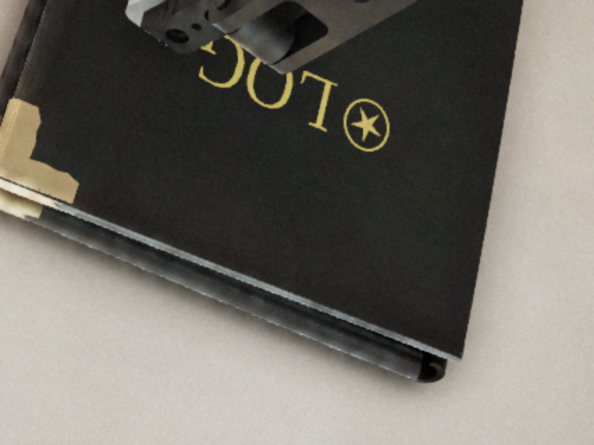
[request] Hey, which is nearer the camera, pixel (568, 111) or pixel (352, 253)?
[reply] pixel (352, 253)
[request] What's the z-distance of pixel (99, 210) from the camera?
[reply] 423 mm
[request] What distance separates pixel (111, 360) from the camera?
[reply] 431 mm
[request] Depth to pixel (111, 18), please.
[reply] 449 mm
